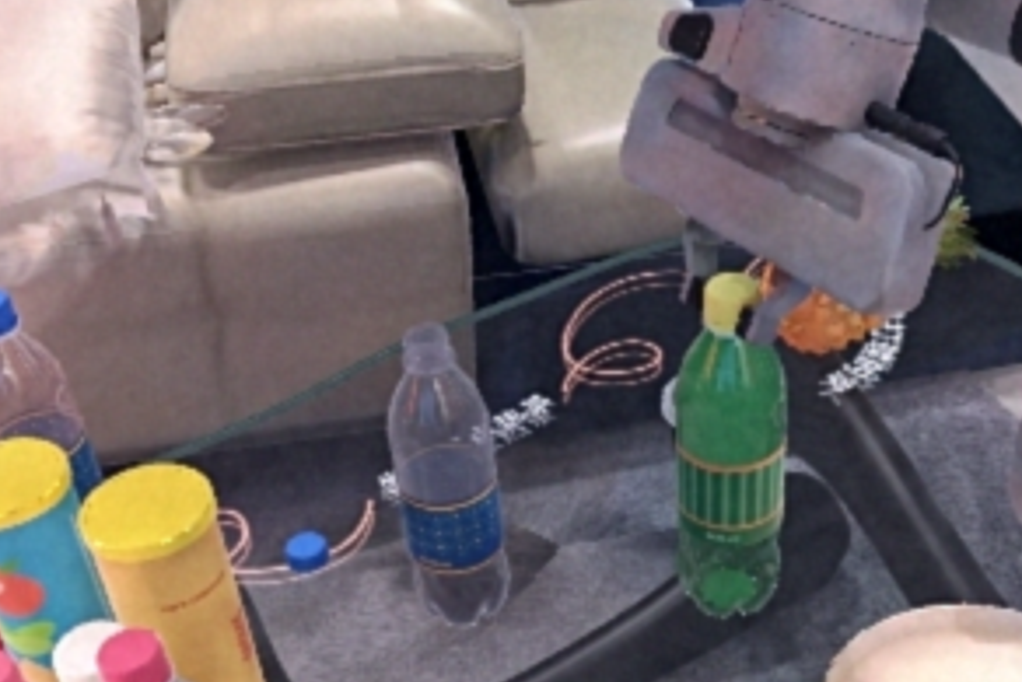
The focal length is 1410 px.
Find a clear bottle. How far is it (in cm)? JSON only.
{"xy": [435, 480], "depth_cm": 86.0}
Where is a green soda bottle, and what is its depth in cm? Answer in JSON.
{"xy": [736, 512], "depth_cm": 81.5}
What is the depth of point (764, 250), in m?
0.717
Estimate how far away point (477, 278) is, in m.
1.561
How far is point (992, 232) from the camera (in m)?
1.654
